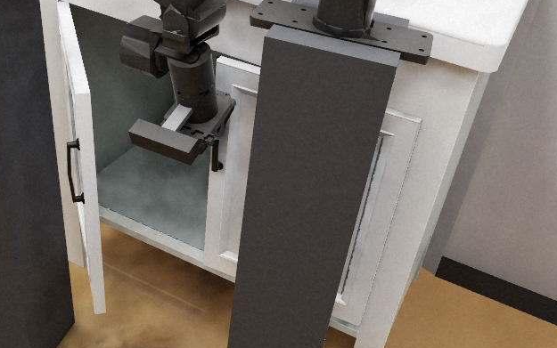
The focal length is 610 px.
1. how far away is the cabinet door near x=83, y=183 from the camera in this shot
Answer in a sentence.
In this image, the depth of the cabinet door near x=83, y=183 is roughly 0.865 metres.
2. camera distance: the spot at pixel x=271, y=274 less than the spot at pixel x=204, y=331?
yes
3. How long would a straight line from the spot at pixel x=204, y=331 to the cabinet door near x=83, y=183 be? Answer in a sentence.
A string stretched from the spot at pixel x=204, y=331 to the cabinet door near x=83, y=183 would measure 0.528 metres.
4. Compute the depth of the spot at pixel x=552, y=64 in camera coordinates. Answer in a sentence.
The z-distance from the camera to the spot at pixel x=552, y=64 is 1.128 metres.
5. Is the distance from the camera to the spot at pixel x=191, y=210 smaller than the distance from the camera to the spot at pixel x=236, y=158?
no
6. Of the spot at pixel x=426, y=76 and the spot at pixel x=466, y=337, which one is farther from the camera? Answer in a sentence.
For the spot at pixel x=466, y=337 versus the spot at pixel x=426, y=76, the deeper object is the spot at pixel x=466, y=337.
